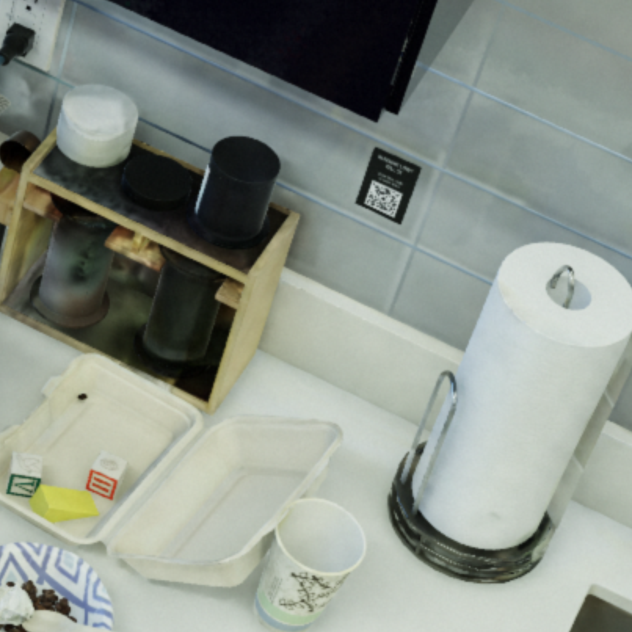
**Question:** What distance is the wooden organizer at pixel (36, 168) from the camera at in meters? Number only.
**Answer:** 2.63

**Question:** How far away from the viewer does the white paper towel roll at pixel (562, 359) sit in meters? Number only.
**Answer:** 2.45

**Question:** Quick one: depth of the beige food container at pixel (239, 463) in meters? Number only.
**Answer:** 2.66

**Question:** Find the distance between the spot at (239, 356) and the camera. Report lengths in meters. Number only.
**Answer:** 2.70

